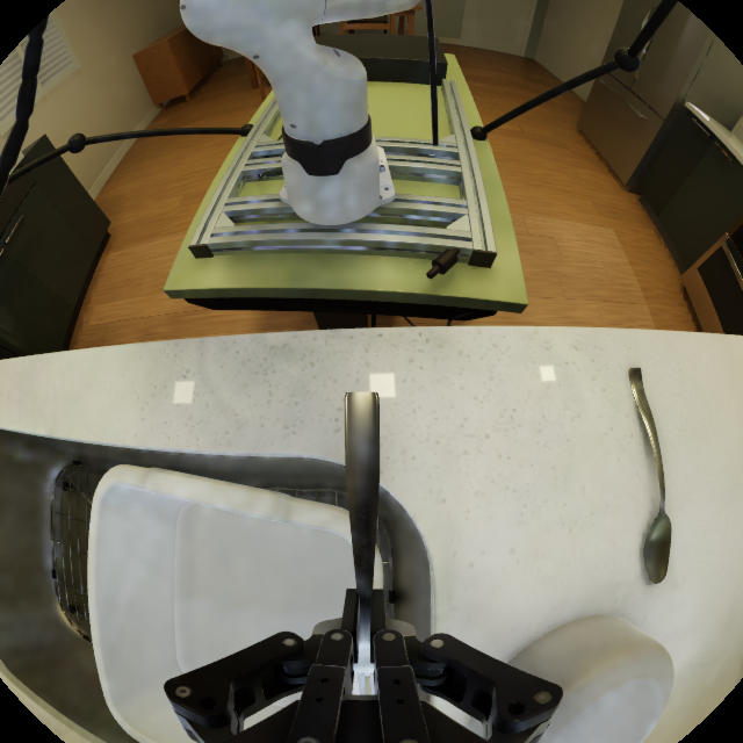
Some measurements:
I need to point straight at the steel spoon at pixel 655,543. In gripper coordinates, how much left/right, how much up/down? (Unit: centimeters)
To line the gripper up with the steel spoon at pixel 655,543 in its own frame, it should move 25.5cm to the right and 2.8cm down.
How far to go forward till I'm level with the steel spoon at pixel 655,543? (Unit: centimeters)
4.8cm or so.
